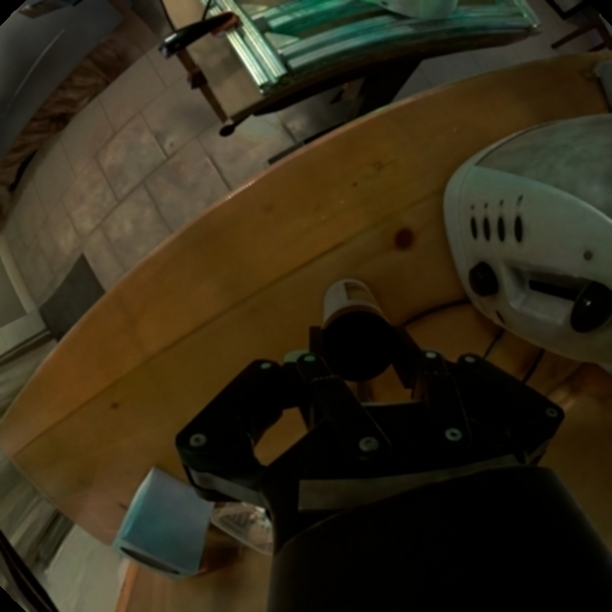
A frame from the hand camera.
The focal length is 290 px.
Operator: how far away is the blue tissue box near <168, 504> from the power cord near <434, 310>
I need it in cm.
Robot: 41.1 cm.
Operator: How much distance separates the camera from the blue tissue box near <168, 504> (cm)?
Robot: 29.6 cm.
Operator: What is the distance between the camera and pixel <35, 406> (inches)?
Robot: 12.4 in.
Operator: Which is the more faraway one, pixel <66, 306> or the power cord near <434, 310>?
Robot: Pixel <66, 306>.
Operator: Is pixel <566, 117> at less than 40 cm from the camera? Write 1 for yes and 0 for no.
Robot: 1
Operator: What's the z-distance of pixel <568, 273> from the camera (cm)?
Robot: 9.3 cm.
